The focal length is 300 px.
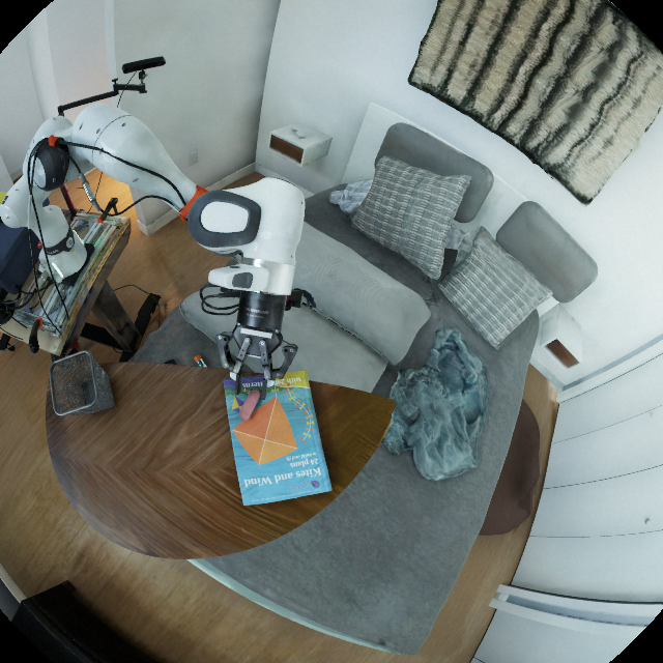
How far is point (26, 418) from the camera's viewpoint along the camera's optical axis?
1.039 metres

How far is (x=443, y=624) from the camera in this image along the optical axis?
42.37 inches

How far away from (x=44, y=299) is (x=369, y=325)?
1.196 metres

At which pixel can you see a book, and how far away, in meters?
(276,457), 0.487 meters

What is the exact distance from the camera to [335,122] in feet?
5.497

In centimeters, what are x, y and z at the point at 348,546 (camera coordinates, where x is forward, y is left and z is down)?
(85.1, -6.0, 74.9)

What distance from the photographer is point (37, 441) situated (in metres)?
1.016

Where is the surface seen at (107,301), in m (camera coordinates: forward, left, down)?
(0.938, 0.882, -0.116)

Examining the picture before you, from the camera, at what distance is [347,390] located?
1.988 feet

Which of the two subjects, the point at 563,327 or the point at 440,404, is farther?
the point at 563,327

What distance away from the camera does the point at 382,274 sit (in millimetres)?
1134

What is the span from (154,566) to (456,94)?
2877 mm

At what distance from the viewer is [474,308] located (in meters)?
1.414

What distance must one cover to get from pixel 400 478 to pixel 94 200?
1.220 metres

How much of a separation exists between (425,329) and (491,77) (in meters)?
1.389

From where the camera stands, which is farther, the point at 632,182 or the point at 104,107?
the point at 632,182

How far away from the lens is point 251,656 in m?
0.824

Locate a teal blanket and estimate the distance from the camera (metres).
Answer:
[437,398], 1.109 metres

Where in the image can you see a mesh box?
(102,387)

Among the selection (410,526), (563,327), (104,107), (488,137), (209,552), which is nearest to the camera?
(104,107)

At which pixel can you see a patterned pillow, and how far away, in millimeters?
(486, 272), 1343 millimeters
